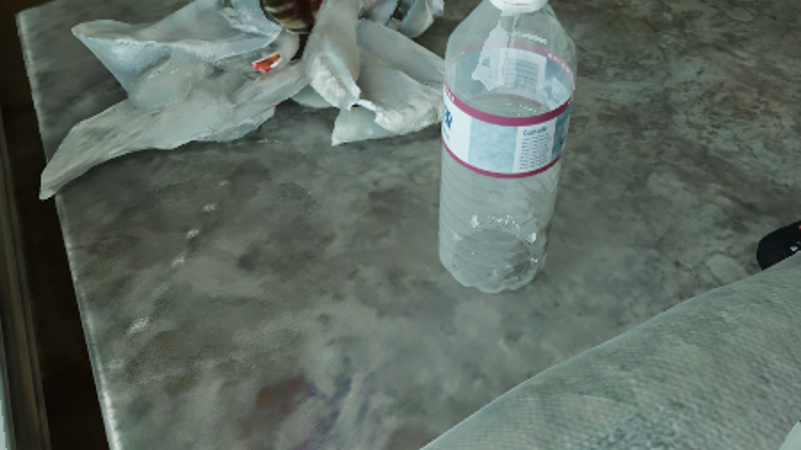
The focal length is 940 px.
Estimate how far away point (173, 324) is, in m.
0.494
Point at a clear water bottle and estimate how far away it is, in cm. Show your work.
Location: (515, 180)
Endpoints: (443, 141), (564, 151)
Span in pixels = sqrt((564 - 443)^2 + (151 - 141)^2) = 121 px
Actual span: about 6.1 cm
Distance = focal length * actual span / span in pixels = 940 * 6.1 / 121 = 47.4 cm
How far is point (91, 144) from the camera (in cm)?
58.0
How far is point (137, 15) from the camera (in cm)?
71.2
